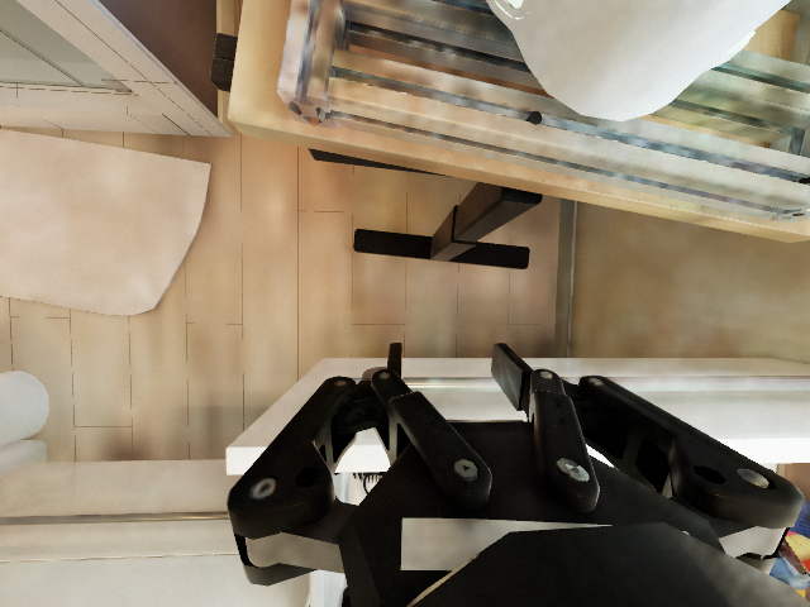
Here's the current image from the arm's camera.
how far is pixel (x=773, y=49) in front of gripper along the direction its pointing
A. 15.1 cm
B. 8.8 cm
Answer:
A
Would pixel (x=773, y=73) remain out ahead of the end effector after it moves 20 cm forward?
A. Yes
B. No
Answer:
B
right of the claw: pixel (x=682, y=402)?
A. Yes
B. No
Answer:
A
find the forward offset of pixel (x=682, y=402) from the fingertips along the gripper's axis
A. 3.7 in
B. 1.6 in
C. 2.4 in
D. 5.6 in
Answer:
C
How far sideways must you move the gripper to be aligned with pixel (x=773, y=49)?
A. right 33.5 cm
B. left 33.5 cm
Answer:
A
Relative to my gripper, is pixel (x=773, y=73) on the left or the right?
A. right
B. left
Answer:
A
